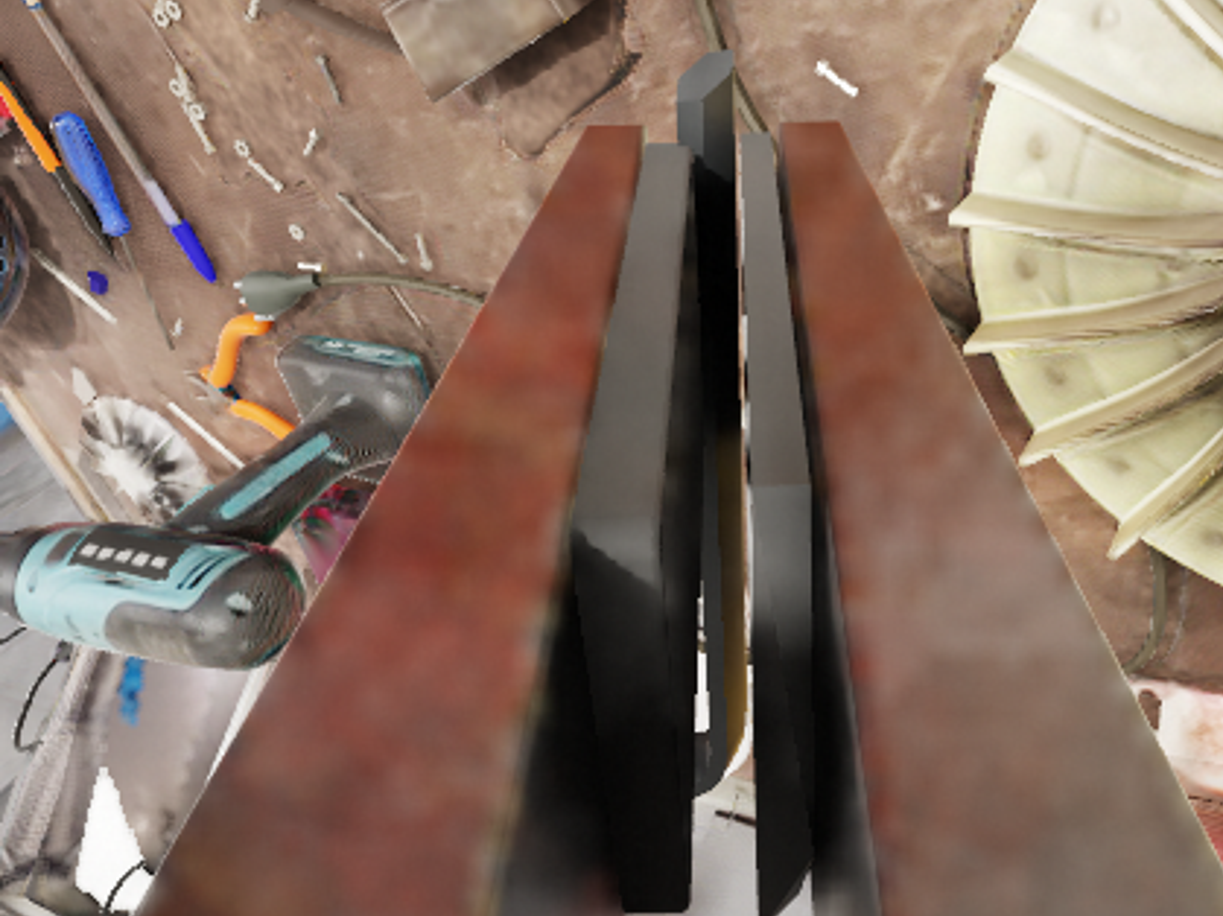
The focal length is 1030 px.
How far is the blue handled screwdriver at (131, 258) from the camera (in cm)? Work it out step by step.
Actual span: about 13.1 cm
Edge pixels: (59, 114), (175, 345)
Apparent span = sqrt((175 - 59)^2 + (345 - 114)^2) = 258 px
Distance from the camera = focal length * actual span / apparent span = 1030 * 13.1 / 258 = 52.3 cm
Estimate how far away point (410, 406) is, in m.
0.493
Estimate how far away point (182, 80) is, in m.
0.445
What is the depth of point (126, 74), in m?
0.462
